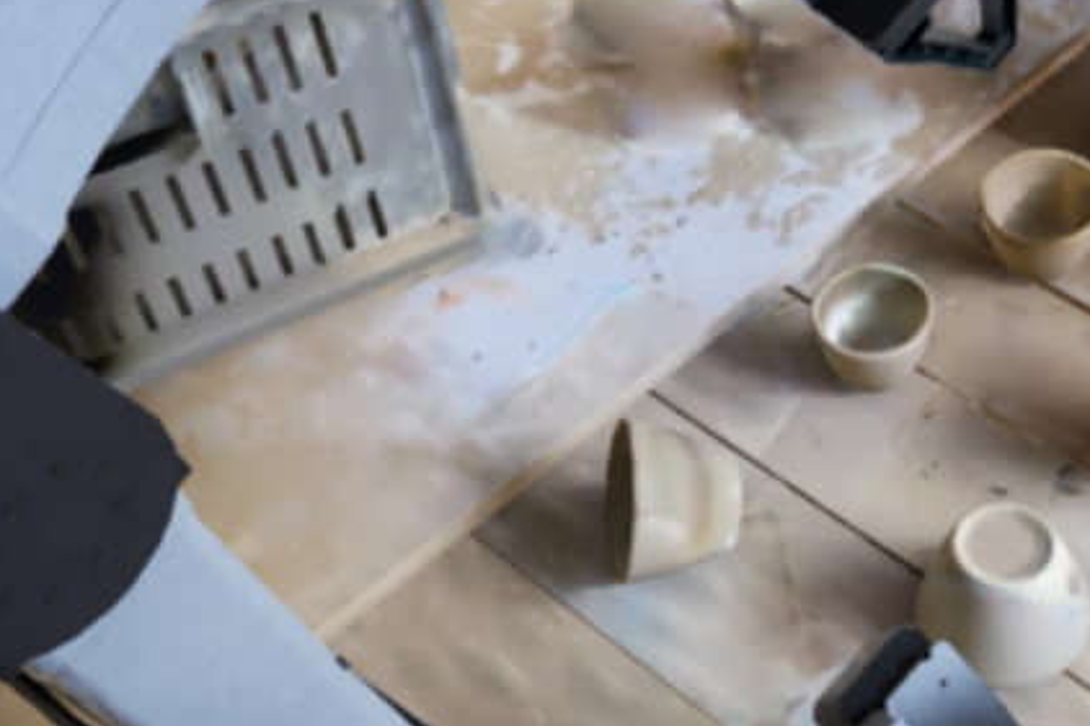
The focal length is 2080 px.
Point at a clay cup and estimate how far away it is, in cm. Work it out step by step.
Position in the image: (990, 592)
Edge pixels: (943, 542), (1079, 652)
Span in the image = √((1079 - 943)² + (652 - 542)²) = 175 px
Physical span ≈ 7.2 cm
Distance from the camera = focal length · physical span / span in the image = 2080 · 7.2 / 175 = 85.6 cm
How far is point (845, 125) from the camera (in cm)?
102.8
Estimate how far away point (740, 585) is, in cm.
86.8
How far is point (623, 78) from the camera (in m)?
1.062
